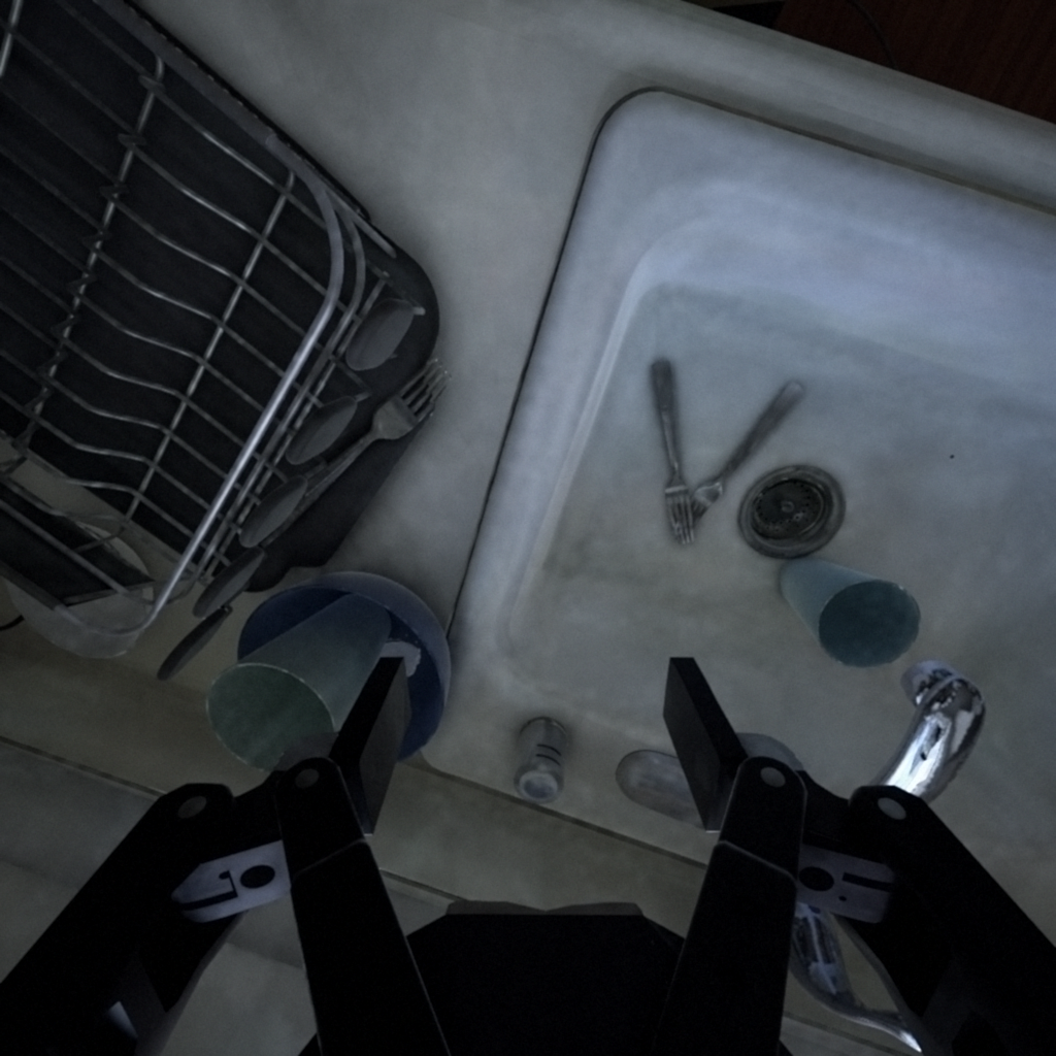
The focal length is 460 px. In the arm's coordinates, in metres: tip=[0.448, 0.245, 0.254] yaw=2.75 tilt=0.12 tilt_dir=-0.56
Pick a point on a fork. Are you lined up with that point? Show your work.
Fork: at (677, 486)
Spot straight below the gripper: (570, 469)
Offset right in the image ≈ 0.119 m
Offset up in the image ≈ -0.036 m
Image right, in the arm's axes = (cos(yaw), sin(yaw)) = (cos(2.75), sin(2.75)) = (-0.924, 0.382)
Image up, in the arm's axes = (-sin(yaw), cos(yaw)) = (-0.382, -0.924)
Move = offset right * image right + offset up * image up = 0.119 * (-0.924, 0.382) + (-0.036) * (-0.382, -0.924) = (-0.096, 0.079) m
New position = tip + move = (0.448, 0.245) + (-0.096, 0.079) = (0.352, 0.324) m
Distance to move = sqrt((-0.096)^2 + 0.079^2) = 0.124 m
Lined up (within 0.02 m)? 0.124 >= 0.02, so no
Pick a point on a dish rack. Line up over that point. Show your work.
Dish rack: at (39, 538)
Spot straight below the gripper: (570, 469)
Offset right in the image ≈ -0.374 m
Offset up in the image ≈ -0.025 m
Image right, in the arm's axes = (cos(yaw), sin(yaw)) = (cos(2.75), sin(2.75)) = (-0.924, 0.382)
Image up, in the arm's axes = (-sin(yaw), cos(yaw)) = (-0.382, -0.924)
Move = offset right * image right + offset up * image up = -0.374 * (-0.924, 0.382) + (-0.025) * (-0.382, -0.924) = (0.355, -0.120) m
New position = tip + move = (0.448, 0.245) + (0.355, -0.120) = (0.803, 0.125) m
Distance to move = sqrt(0.355^2 + (-0.120)^2) = 0.375 m
Already lined up (within 0.02 m)? 0.375 >= 0.02, so no
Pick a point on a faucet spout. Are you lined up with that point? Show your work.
Faucet spout: at (944, 689)
Spot straight below the gripper: (570, 469)
Offset right in the image ≈ 0.178 m
Offset up in the image ≈ -0.050 m
Image right, in the arm's axes = (cos(yaw), sin(yaw)) = (cos(2.75), sin(2.75)) = (-0.924, 0.382)
Image up, in the arm's axes = (-sin(yaw), cos(yaw)) = (-0.382, -0.924)
Move = offset right * image right + offset up * image up = 0.178 * (-0.924, 0.382) + (-0.050) * (-0.382, -0.924) = (-0.145, 0.114) m
New position = tip + move = (0.448, 0.245) + (-0.145, 0.114) = (0.303, 0.359) m
Distance to move = sqrt((-0.145)^2 + 0.114^2) = 0.184 m
Lined up (within 0.02 m)? 0.184 >= 0.02, so no
